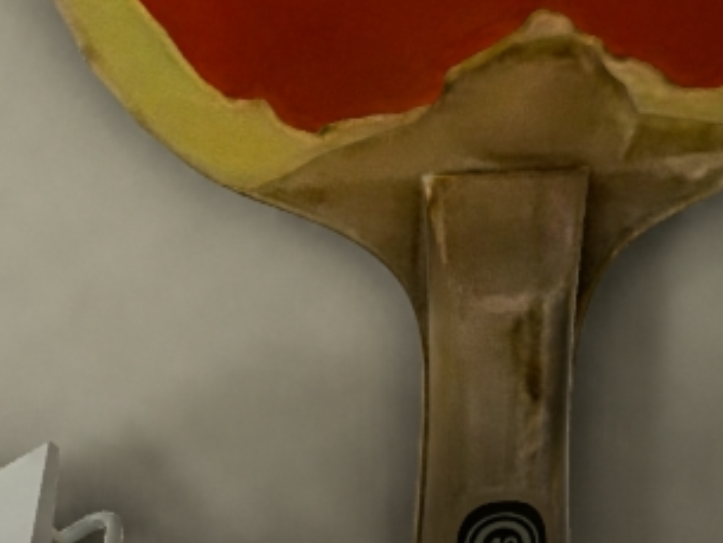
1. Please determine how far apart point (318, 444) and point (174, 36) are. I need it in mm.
about 93mm
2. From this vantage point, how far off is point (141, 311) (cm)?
about 25.1cm
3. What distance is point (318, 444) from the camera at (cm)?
about 27.0cm
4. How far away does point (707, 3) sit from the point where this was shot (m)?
about 0.217m
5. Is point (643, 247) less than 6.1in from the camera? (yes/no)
no
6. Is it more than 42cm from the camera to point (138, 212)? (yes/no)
no
